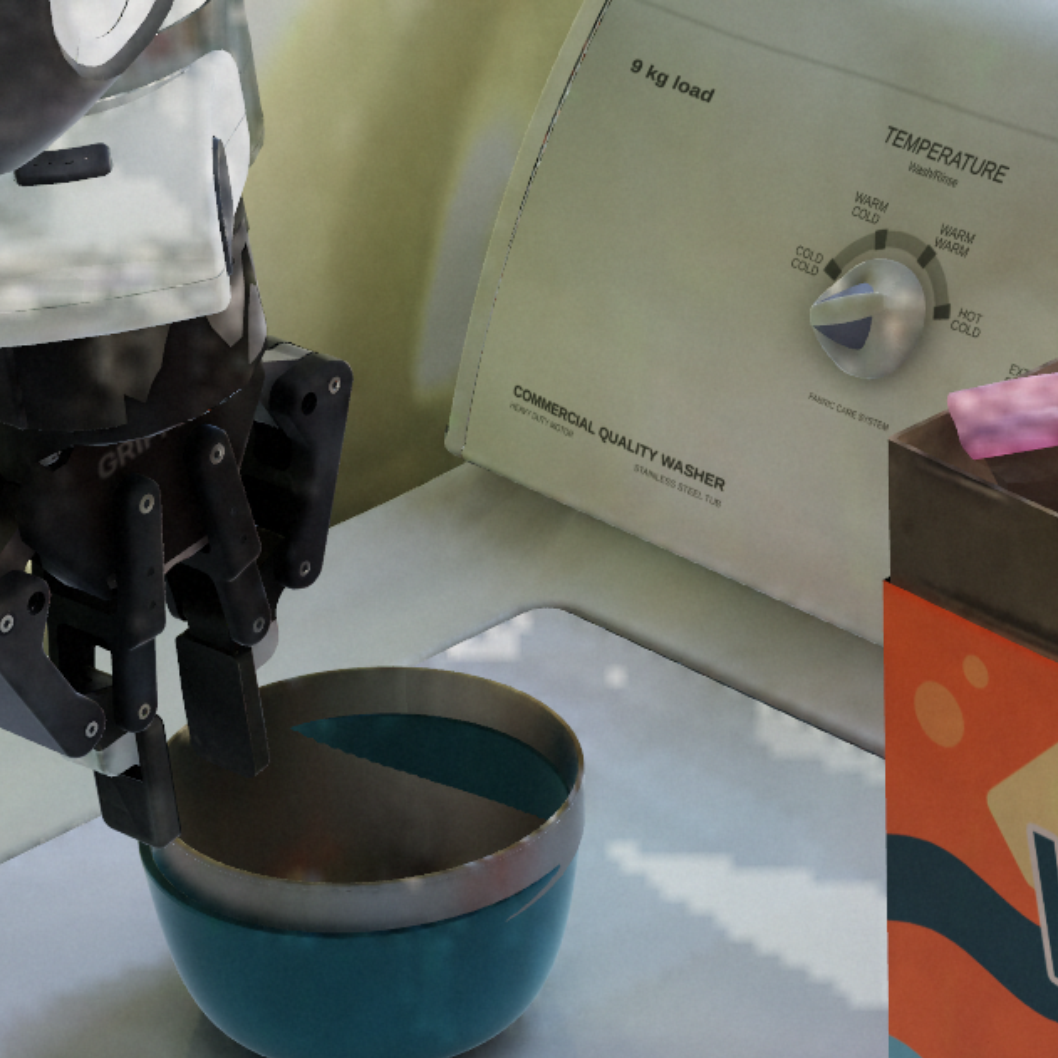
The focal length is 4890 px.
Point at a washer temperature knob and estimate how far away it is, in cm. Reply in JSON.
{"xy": [882, 339], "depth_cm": 142.1}
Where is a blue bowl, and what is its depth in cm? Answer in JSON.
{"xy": [349, 1003], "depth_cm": 125.5}
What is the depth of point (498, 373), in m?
1.546
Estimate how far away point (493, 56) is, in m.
1.608
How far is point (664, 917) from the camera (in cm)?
134.2
